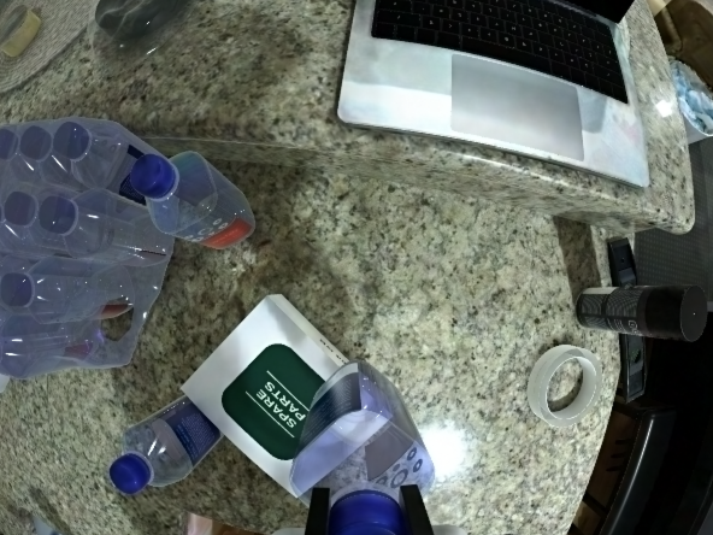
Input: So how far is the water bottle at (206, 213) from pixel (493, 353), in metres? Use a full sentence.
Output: Measured point to point, the water bottle at (206, 213) and pixel (493, 353) are 0.333 m apart.
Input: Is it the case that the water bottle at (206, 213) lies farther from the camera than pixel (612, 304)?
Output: Nope.
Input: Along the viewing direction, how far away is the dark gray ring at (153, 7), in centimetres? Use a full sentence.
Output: Seen from the camera, the dark gray ring at (153, 7) lies at a depth of 24.6 cm.
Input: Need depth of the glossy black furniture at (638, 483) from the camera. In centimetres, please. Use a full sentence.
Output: The glossy black furniture at (638, 483) sits 75.4 cm from the camera.
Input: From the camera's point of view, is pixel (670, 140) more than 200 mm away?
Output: Yep.
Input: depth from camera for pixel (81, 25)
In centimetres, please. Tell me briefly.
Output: Pixel (81, 25) sits 27.3 cm from the camera.
